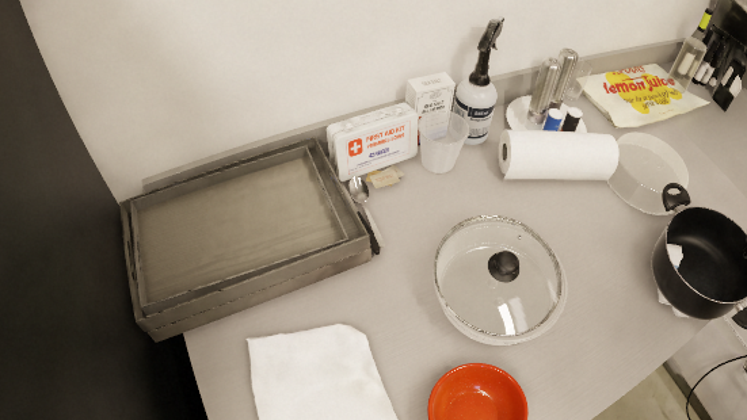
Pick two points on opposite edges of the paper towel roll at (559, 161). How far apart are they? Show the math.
Actual span ≈ 11.2 cm
Opposite edges: (559, 131), (559, 178)
Apparent span = 178 − 131 = 47 px
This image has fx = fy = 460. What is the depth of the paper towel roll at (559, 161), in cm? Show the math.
Depth = focal length × actual span / apparent span = 460 × 11.2 / 47 = 109.6 cm
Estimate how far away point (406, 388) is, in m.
0.740
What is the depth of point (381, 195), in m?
1.004
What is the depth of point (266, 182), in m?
0.937
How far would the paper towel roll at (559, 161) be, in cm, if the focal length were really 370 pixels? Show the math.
Depth = focal length × actual span / apparent span = 370 × 11.2 / 47 = 88.2 cm
